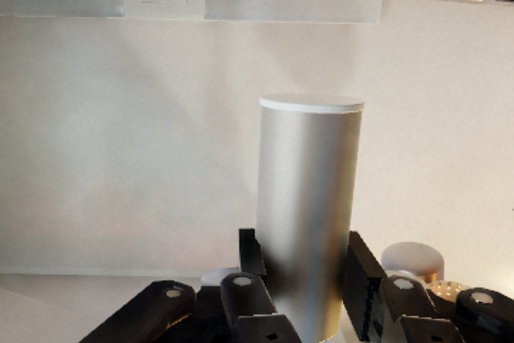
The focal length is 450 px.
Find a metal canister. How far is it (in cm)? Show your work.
Location: (316, 221)
Opposite edges: (256, 216), (350, 220)
Apparent size = √((350 - 256)² + (220 - 216)²) = 94 px
True size ≈ 3.0 cm
Distance = focal length × true size / apparent size = 450 × 3.0 / 94 = 14.4 cm
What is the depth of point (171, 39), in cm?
68.6
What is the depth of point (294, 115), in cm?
13.2
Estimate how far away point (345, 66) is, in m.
0.696
